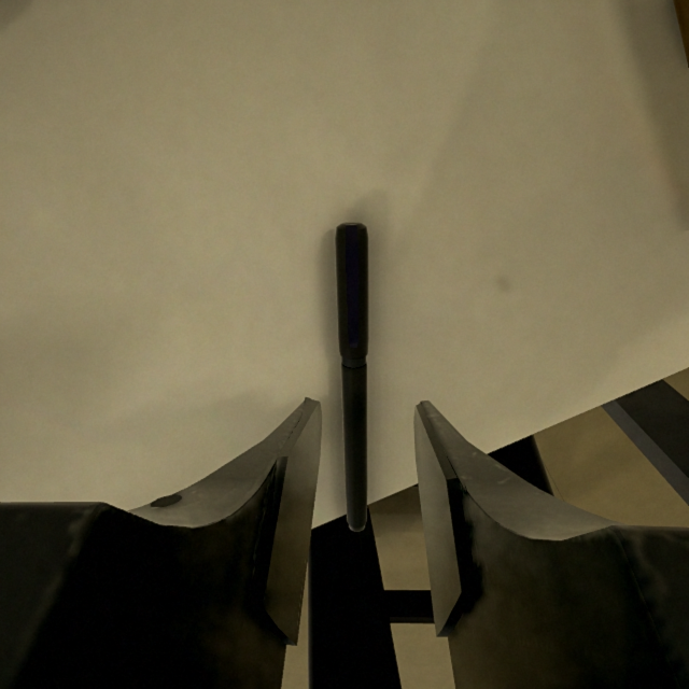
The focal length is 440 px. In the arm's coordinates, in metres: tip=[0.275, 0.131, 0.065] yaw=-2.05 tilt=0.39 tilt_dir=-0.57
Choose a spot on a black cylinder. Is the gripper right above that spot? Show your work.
Black cylinder: pixel (354, 312)
Spot straight below the gripper: (362, 357)
Gap right in the image: about -0.004 m
Gap up in the image: about 0.021 m
Image right, in the arm's axes = (cos(yaw), sin(yaw)) = (cos(-2.05), sin(-2.05)) = (-0.461, -0.887)
Image up, in the arm's axes = (-sin(yaw), cos(yaw)) = (0.887, -0.461)
Move = gap right * image right + gap up * image up = -0.004 * (-0.461, -0.887) + 0.021 * (0.887, -0.461) = (0.020, -0.006) m
Goal = tip + move = (0.275, 0.131) + (0.020, -0.006) = (0.295, 0.125) m
Length of the move = sqrt(0.020^2 + (-0.006)^2) = 0.021 m
Lined up (within 0.02 m)? 0.021 >= 0.02, so no
